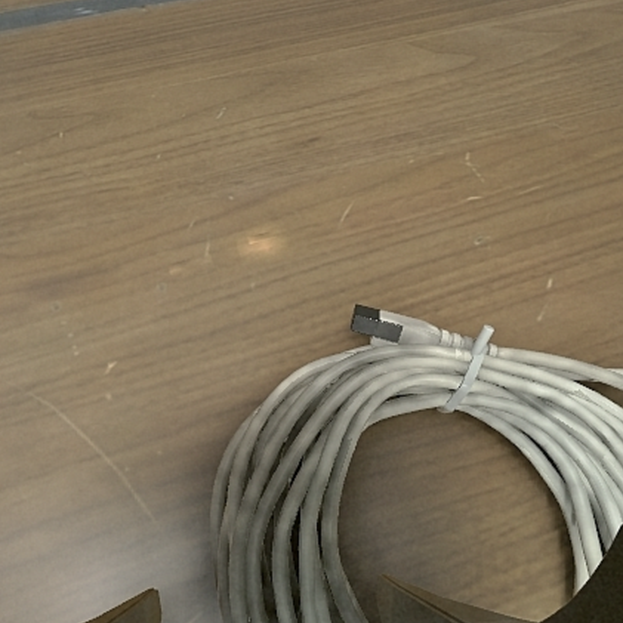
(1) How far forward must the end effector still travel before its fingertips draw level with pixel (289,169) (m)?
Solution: 0.133 m
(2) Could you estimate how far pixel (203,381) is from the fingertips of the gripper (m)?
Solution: 0.077 m
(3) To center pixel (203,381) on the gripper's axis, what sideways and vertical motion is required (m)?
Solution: Left 0.024 m, up 0.041 m
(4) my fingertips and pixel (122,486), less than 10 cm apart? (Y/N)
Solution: Y
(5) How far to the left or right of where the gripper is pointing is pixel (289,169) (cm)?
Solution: Right 1.5 cm
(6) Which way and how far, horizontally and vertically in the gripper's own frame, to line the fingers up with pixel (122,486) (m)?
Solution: Left 0.053 m, up 0.012 m
